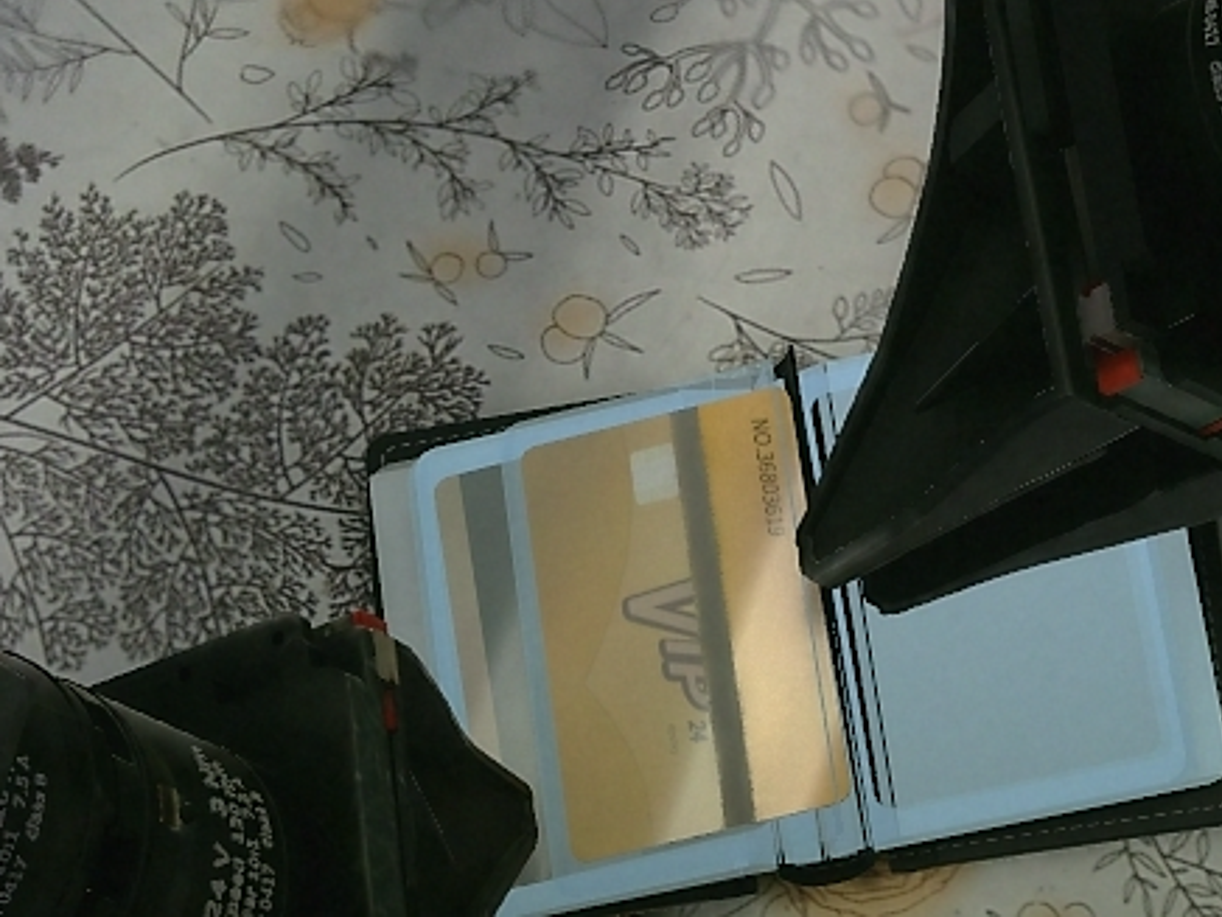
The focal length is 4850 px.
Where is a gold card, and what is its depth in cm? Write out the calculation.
Pixel: (735, 489)
Edges: (726, 609), (804, 598)
Size in pixels = sqrt((804 - 726)^2 + (609 - 598)^2) = 79 px
True size ≈ 1.5 cm
Depth = focal length * true size / size in pixels = 4850 * 1.5 / 79 = 92.1 cm
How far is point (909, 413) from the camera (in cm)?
88.6
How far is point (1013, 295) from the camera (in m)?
0.88
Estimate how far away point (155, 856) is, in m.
0.75
